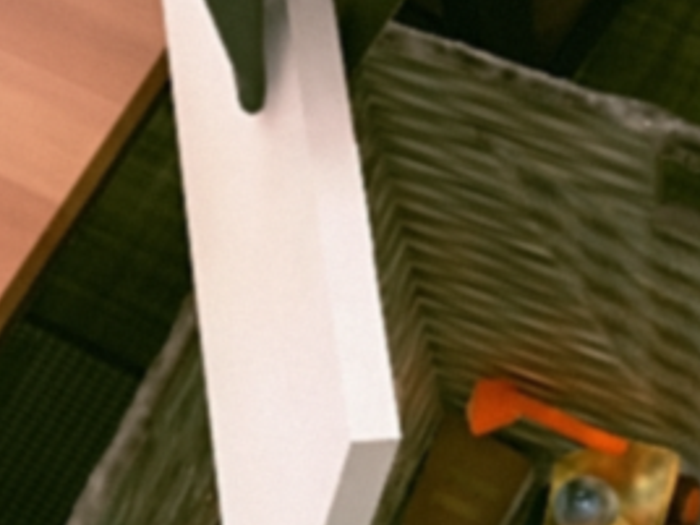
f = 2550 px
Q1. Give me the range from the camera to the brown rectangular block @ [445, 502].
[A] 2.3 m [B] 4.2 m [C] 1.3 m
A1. C

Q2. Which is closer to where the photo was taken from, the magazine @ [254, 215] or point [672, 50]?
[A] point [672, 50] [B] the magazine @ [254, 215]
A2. B

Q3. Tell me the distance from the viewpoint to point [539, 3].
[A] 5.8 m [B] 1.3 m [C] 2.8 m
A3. B

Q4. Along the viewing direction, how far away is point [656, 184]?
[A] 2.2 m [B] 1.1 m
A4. B

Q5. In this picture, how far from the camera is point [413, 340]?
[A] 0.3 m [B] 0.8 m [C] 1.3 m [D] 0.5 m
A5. C

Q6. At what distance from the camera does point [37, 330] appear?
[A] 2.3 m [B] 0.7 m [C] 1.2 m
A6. C

